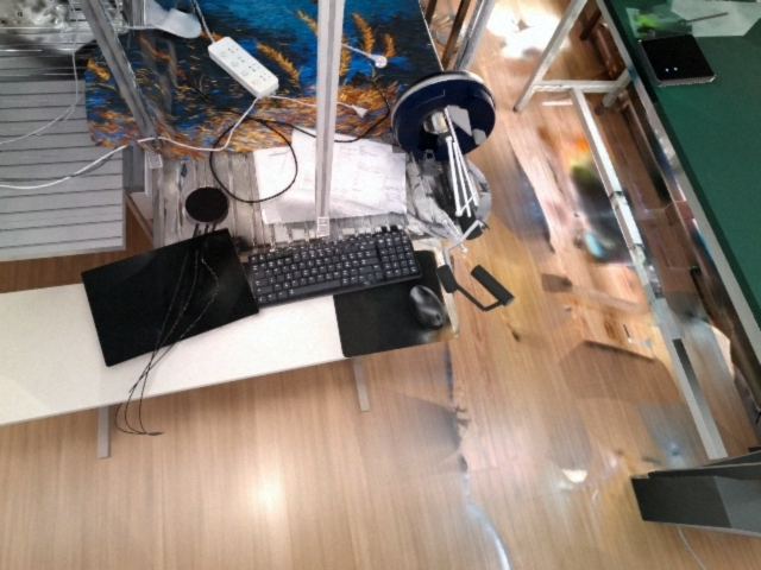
1. Would you say the white power strip seen at (237, 56) or the black keyboard seen at (315, 274) is farther from the camera?
The white power strip
2. What's the real length of the black keyboard seen at (315, 274), longest dimension?
38.3 cm
